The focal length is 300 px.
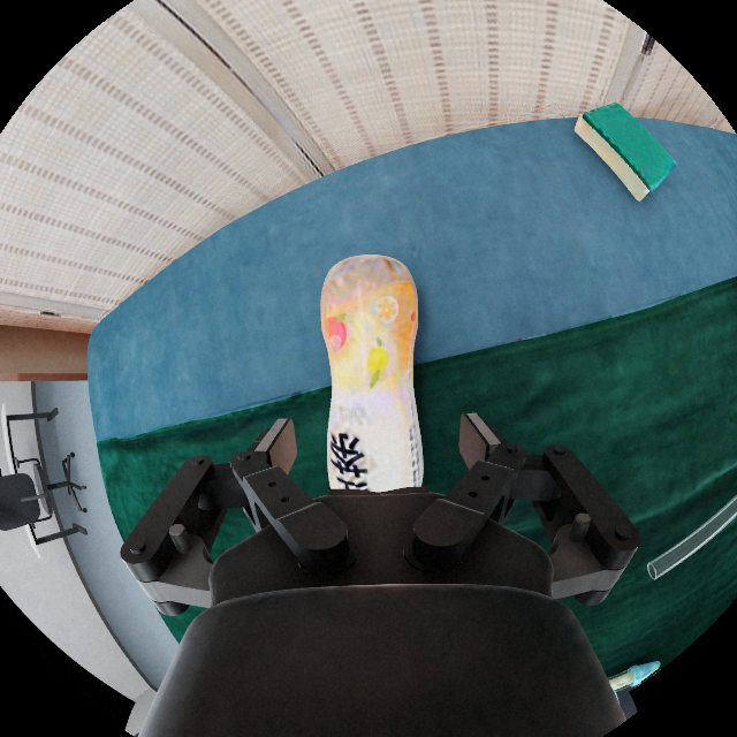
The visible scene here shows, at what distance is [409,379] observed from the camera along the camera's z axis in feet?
0.608

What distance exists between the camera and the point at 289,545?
6.0 centimetres

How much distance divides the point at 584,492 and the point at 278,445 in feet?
0.384

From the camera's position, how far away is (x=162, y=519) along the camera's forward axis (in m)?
0.065

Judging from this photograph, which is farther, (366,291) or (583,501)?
(366,291)

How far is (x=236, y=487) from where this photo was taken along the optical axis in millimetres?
99

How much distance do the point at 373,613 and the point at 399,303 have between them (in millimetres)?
164

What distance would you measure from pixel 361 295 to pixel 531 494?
5.27 inches

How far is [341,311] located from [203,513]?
0.421 feet

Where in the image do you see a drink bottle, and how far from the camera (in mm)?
(373, 403), 171 mm

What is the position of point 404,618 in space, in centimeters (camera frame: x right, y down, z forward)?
(0.4, 2.5, 2.3)

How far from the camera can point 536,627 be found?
0.021 metres

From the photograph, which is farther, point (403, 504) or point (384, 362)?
point (384, 362)

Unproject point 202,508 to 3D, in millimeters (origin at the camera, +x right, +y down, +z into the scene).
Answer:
(-65, 55, 97)

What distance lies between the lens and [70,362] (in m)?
0.423

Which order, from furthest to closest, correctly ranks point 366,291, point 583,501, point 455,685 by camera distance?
point 366,291
point 583,501
point 455,685

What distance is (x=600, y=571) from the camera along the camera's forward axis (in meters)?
0.047

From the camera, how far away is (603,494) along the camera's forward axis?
6.6 cm
